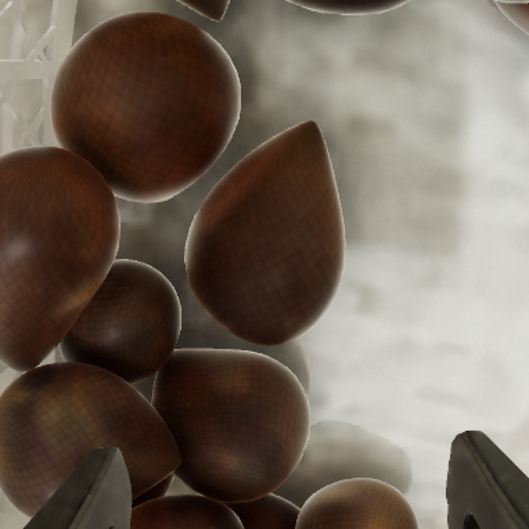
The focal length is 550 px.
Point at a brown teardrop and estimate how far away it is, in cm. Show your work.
Location: (280, 281)
Edges: (244, 156), (287, 343)
Size in the image = √((287 - 244)² + (343 - 156)²) = 192 px
Real size ≈ 5.4 cm
Depth = focal length × real size / size in the image = 550 × 5.4 / 192 = 15.5 cm
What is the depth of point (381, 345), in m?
0.195
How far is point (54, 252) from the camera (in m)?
0.131
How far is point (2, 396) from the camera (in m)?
0.161
